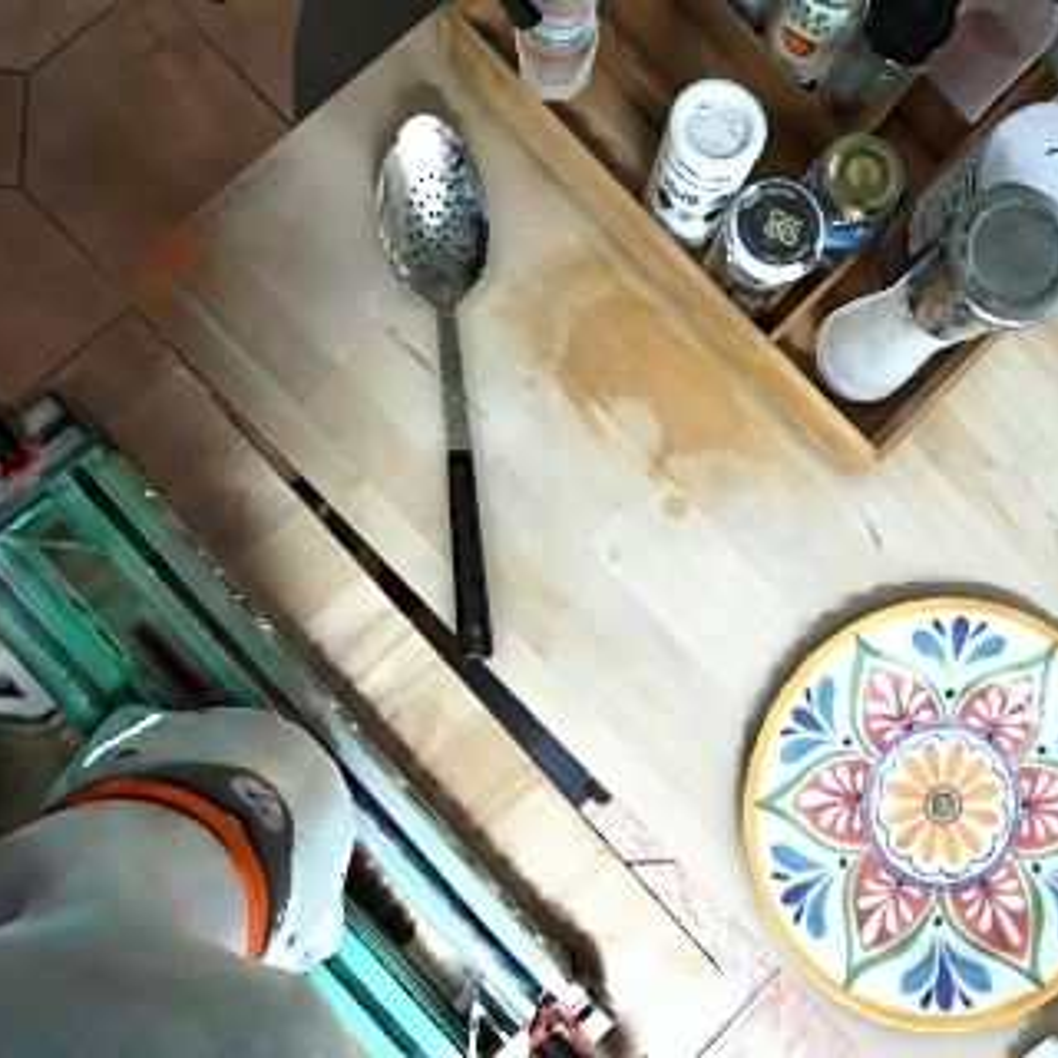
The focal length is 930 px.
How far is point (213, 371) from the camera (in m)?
0.548
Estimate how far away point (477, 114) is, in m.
0.577
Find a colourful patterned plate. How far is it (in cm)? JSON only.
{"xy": [1013, 871], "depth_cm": 59.3}
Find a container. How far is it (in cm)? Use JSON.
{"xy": [563, 34], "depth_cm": 48.3}
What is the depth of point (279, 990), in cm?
22.7
